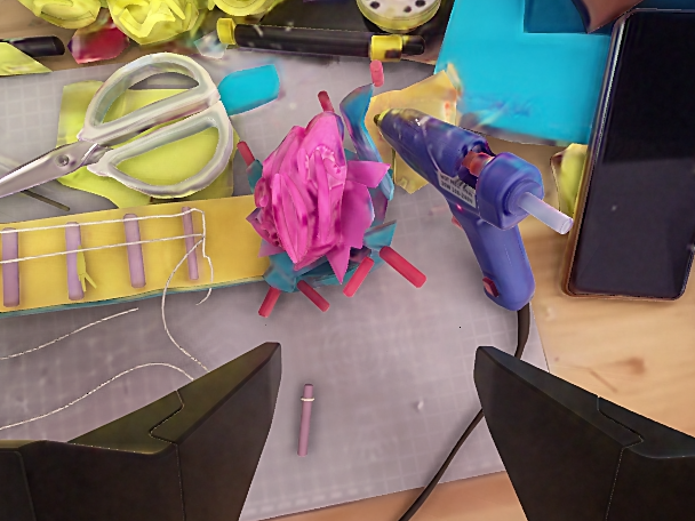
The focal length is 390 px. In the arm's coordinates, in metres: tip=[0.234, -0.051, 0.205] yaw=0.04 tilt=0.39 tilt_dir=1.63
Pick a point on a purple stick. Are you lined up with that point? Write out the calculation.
Purple stick: pixel (305, 424)
Going straight down, the gripper lands at: (365, 334)
Error right in the picture ≈ -0.034 m
Error up in the picture ≈ -0.052 m
Picture right, in the arm's axes = (cos(yaw), sin(yaw)) = (cos(0.04), sin(0.04)) = (0.999, 0.040)
Picture up, in the arm's axes = (-sin(yaw), cos(yaw)) = (-0.040, 0.999)
Move = error right × picture right + error up × picture up = -0.034 × (0.999, 0.040) + (-0.052) × (-0.040, 0.999) = (-0.032, -0.053) m
New position = tip + move = (0.234, -0.051) + (-0.032, -0.053) = (0.202, -0.104) m
Distance to move = √((-0.032)² + (-0.053)²) = 0.062 m
Lined up (within 0.02 m)? 0.062 ≥ 0.02, so no
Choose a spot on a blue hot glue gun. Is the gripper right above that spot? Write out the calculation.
Blue hot glue gun: pixel (490, 210)
Going straight down, the gripper lands at: (365, 334)
Error right in the picture ≈ 0.050 m
Error up in the picture ≈ 0.058 m
Picture right, in the arm's axes = (cos(yaw), sin(yaw)) = (cos(0.04), sin(0.04)) = (0.999, 0.040)
Picture up, in the arm's axes = (-sin(yaw), cos(yaw)) = (-0.040, 0.999)
Move = error right × picture right + error up × picture up = 0.050 × (0.999, 0.040) + 0.058 × (-0.040, 0.999) = (0.048, 0.060) m
New position = tip + move = (0.234, -0.051) + (0.048, 0.060) = (0.282, 0.009) m
Distance to move = √(0.048² + 0.060²) = 0.077 m
Lined up (within 0.02 m)? 0.077 ≥ 0.02, so no
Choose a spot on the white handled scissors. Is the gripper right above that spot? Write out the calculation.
White handled scissors: pixel (66, 162)
Going straight down, the gripper lands at: (365, 334)
Error right in the picture ≈ -0.181 m
Error up in the picture ≈ 0.098 m
Picture right, in the arm's axes = (cos(yaw), sin(yaw)) = (cos(0.04), sin(0.04)) = (0.999, 0.040)
Picture up, in the arm's axes = (-sin(yaw), cos(yaw)) = (-0.040, 0.999)
Move = error right × picture right + error up × picture up = -0.181 × (0.999, 0.040) + 0.098 × (-0.040, 0.999) = (-0.185, 0.091) m
New position = tip + move = (0.234, -0.051) + (-0.185, 0.091) = (0.049, 0.040) m
Distance to move = √((-0.185)² + 0.091²) = 0.206 m
Lined up (within 0.02 m)? 0.206 ≥ 0.02, so no
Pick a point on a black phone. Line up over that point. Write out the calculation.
Black phone: pixel (646, 243)
Going straight down, the gripper lands at: (365, 334)
Error right in the picture ≈ 0.167 m
Error up in the picture ≈ 0.057 m
Picture right, in the arm's axes = (cos(yaw), sin(yaw)) = (cos(0.04), sin(0.04)) = (0.999, 0.040)
Picture up, in the arm's axes = (-sin(yaw), cos(yaw)) = (-0.040, 0.999)
Move = error right × picture right + error up × picture up = 0.167 × (0.999, 0.040) + 0.057 × (-0.040, 0.999) = (0.165, 0.064) m
New position = tip + move = (0.234, -0.051) + (0.165, 0.064) = (0.399, 0.013) m
Distance to move = √(0.165² + 0.064²) = 0.177 m
Lined up to begin with (within 0.02 m)? 0.177 ≥ 0.02, so no
